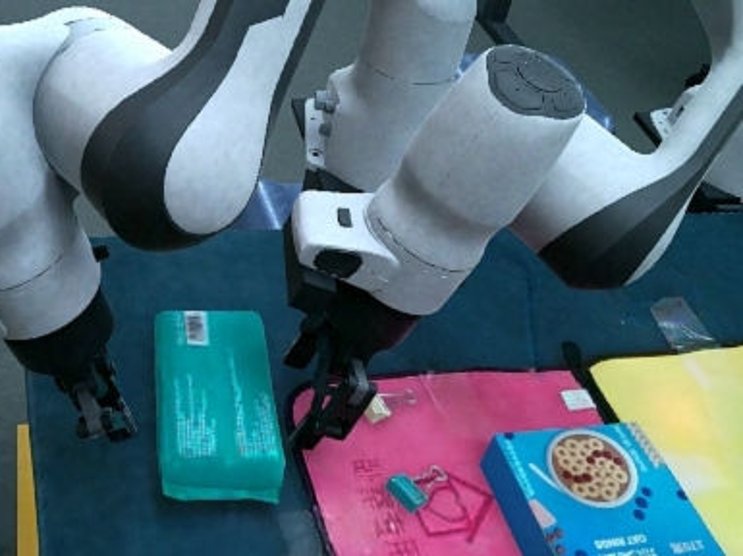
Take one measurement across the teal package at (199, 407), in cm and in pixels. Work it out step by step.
True size ≈ 9.6 cm
Endpoints: (156, 408), (275, 406)
Size in pixels = sqrt((275 - 156)^2 + (408 - 406)^2) = 119 px
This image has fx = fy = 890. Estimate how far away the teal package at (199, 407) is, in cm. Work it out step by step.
Depth = focal length * true size / size in pixels = 890 * 9.6 / 119 = 71.8 cm
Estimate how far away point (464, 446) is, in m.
0.772
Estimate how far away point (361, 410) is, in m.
0.667
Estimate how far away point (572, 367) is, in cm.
86.1
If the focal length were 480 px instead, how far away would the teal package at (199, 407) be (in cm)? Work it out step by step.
Depth = focal length * true size / size in pixels = 480 * 9.6 / 119 = 38.7 cm
